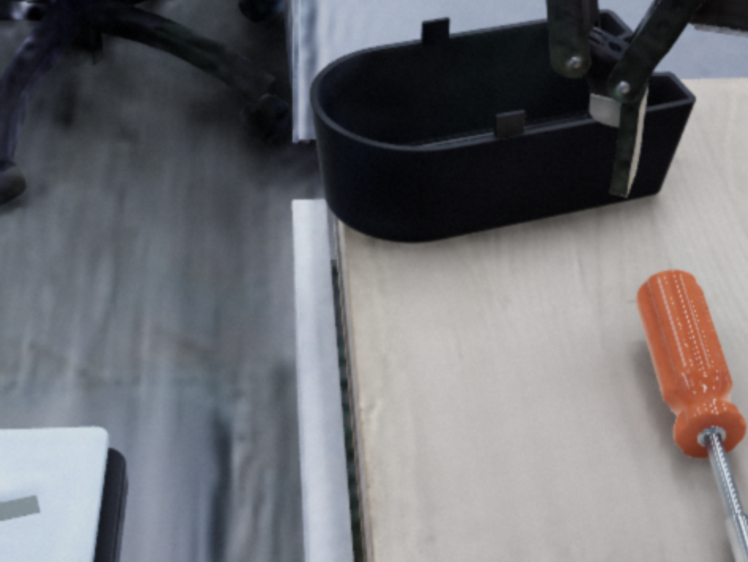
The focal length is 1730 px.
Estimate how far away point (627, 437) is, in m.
0.711
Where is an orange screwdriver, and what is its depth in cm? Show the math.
Pixel: (693, 383)
Edges: (673, 428), (736, 408)
Apparent size = √((736 − 673)² + (428 − 408)²) = 66 px
Physical size ≈ 2.6 cm
Depth = focal length × physical size / apparent size = 1730 × 2.6 / 66 = 68.2 cm
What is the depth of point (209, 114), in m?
2.477
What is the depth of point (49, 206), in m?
2.277
